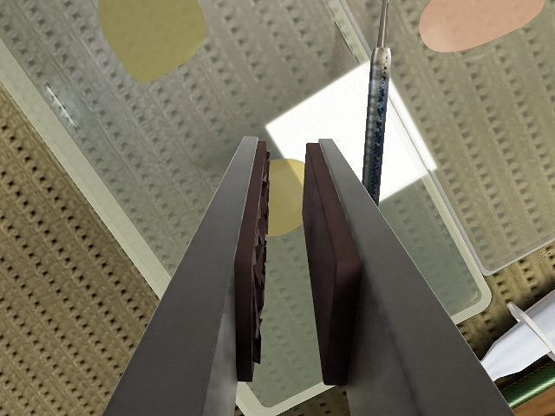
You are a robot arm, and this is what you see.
Question: The spot at pixel (35, 276) and the spot at pixel (72, 408): distance in centimetres?
Answer: about 5.5 centimeters

Question: Tell me the distance from the camera to the spot at pixel (331, 292). Measure in centimetres.
Answer: about 4.6 centimeters

Question: camera to the spot at pixel (102, 248) distance pls
Measure in centimetres.
Answer: about 13.5 centimeters

